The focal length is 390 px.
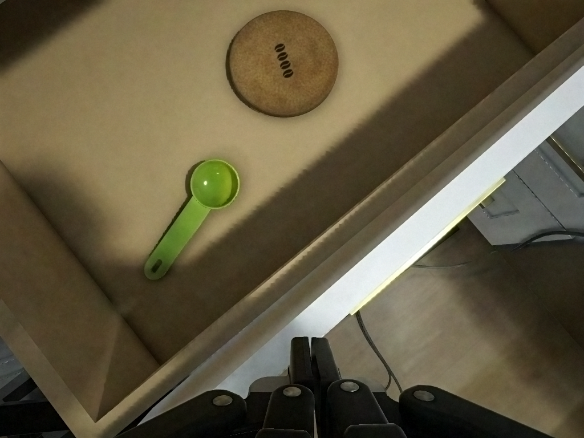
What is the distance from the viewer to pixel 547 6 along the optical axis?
326mm

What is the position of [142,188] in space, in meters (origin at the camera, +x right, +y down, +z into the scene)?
(-0.130, -0.026, 0.342)

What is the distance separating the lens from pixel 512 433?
8.4 centimetres

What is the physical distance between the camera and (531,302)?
3.520 feet

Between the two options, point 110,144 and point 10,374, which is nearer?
point 110,144

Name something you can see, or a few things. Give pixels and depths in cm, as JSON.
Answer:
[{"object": "brown lid", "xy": [291, 54], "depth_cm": 34.8}, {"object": "green measuring spoon", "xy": [215, 183], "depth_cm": 34.2}]

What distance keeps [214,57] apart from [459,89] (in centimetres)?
22.6

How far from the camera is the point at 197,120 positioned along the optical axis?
0.350m

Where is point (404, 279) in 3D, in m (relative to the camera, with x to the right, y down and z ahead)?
(0.306, 0.165, 1.069)

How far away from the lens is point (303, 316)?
18.3 centimetres

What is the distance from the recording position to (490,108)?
23.7 centimetres

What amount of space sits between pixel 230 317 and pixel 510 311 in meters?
1.073

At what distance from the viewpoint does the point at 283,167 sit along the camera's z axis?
34.8cm

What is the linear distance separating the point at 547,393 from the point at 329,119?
1098 mm

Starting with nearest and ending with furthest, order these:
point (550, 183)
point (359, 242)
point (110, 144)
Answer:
point (359, 242) → point (110, 144) → point (550, 183)

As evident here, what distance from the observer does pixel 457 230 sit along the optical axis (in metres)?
1.082

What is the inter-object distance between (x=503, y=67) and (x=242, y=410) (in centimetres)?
38.7

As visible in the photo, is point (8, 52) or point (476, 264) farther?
point (476, 264)
